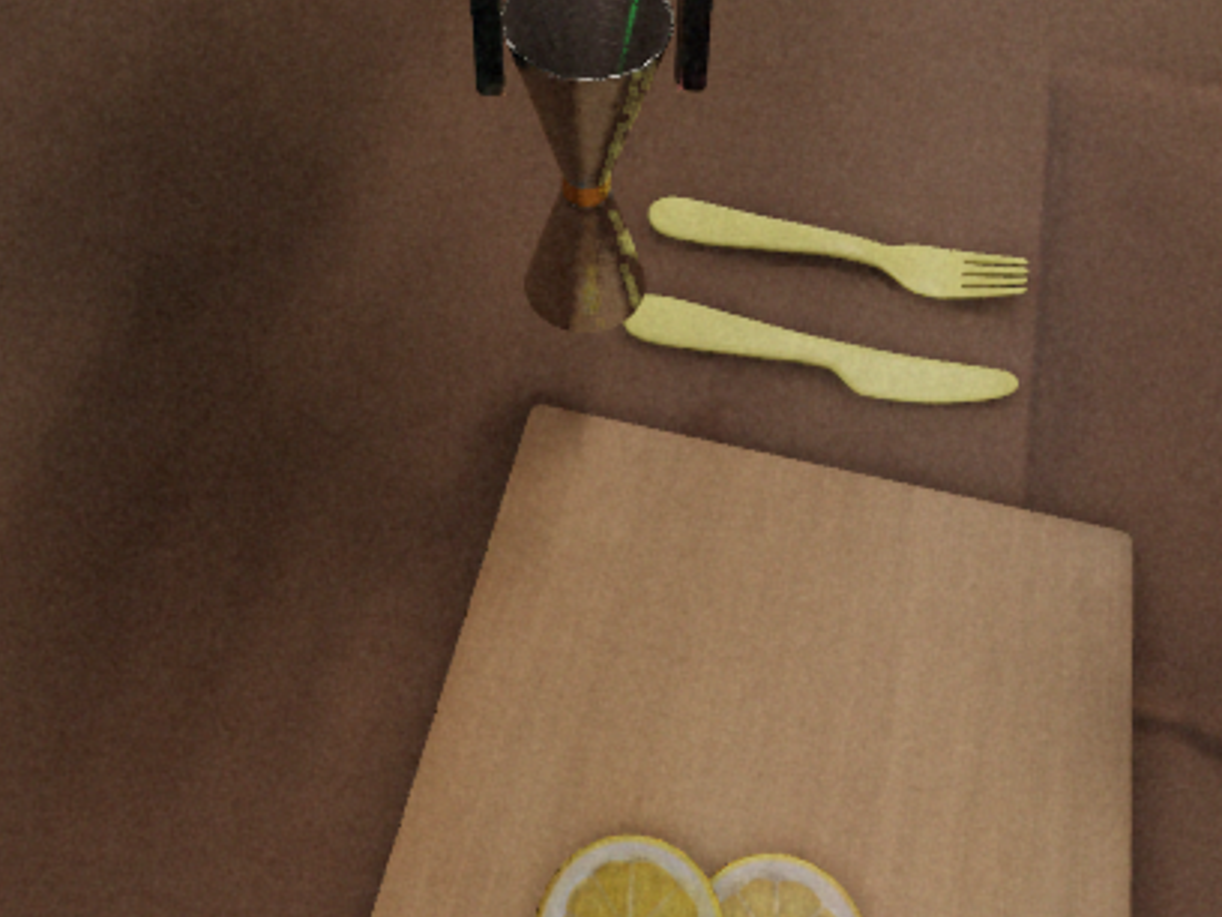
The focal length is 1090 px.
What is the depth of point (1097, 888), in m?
0.359
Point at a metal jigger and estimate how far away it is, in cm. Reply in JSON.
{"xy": [585, 265], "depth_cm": 36.7}
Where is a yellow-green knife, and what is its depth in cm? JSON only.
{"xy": [968, 382], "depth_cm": 46.1}
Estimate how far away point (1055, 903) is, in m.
0.356
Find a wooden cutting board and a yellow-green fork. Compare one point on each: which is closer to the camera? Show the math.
Wooden cutting board: at (606, 672), depth ≈ 38.8 cm
Yellow-green fork: at (711, 229), depth ≈ 49.3 cm
Depths: 38.8 < 49.3
Closer: wooden cutting board
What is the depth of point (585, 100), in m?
0.295
